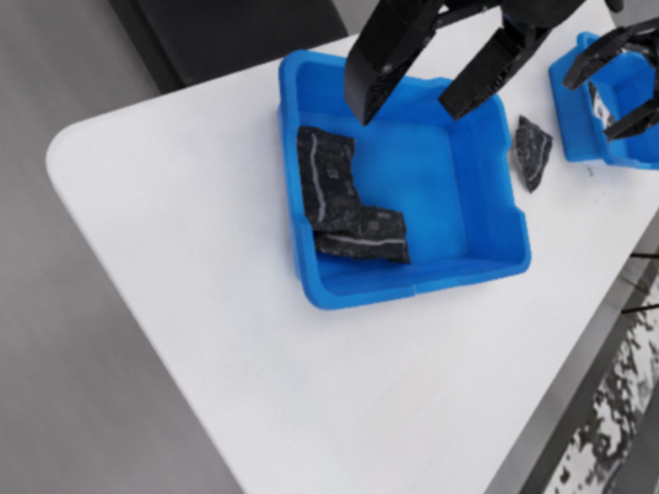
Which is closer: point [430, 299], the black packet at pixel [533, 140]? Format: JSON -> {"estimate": "point [430, 299]"}
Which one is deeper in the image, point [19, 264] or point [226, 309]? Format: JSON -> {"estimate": "point [19, 264]"}
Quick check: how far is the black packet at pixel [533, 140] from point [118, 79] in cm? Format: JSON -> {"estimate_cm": 103}
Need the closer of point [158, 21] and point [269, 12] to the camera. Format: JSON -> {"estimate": "point [158, 21]"}
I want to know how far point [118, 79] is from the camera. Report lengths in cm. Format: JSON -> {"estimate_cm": 100}
